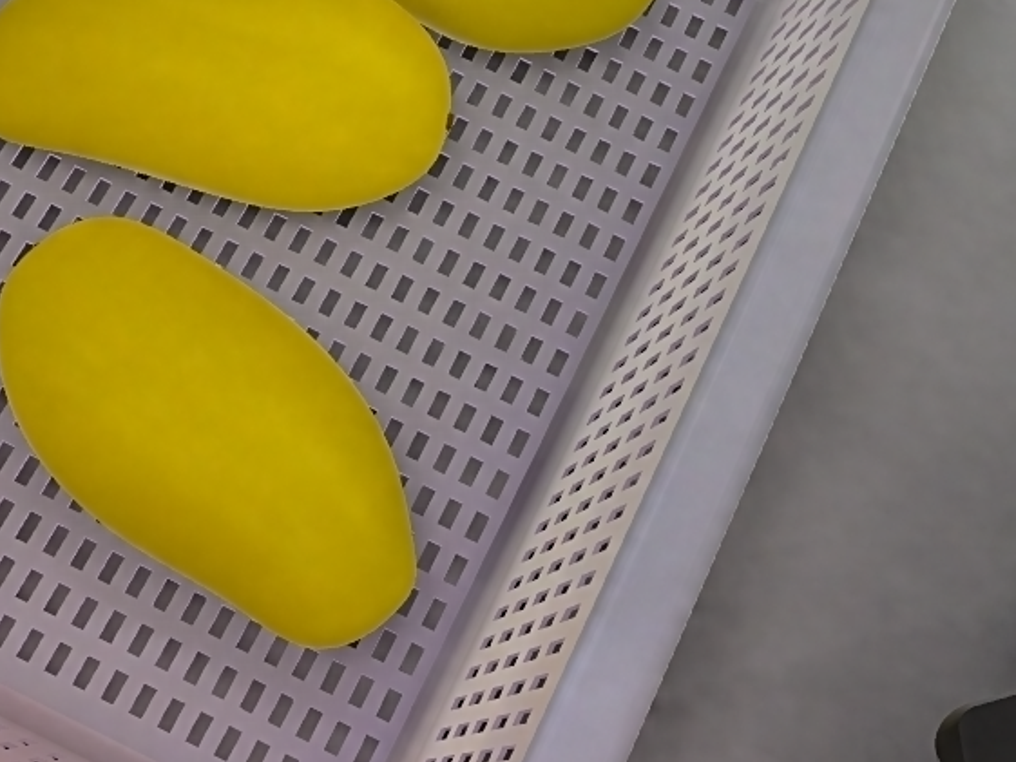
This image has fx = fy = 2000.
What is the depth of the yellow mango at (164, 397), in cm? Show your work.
Actual size ≈ 11.9 cm
Edges: (7, 279), (414, 584)
Size in pixels = √((414 - 7)² + (584 - 279)²) = 509 px
Distance = focal length · actual size / size in pixels = 2000 · 11.9 / 509 = 46.8 cm
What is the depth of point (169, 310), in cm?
45.9
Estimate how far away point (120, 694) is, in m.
0.471
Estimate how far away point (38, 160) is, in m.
0.526
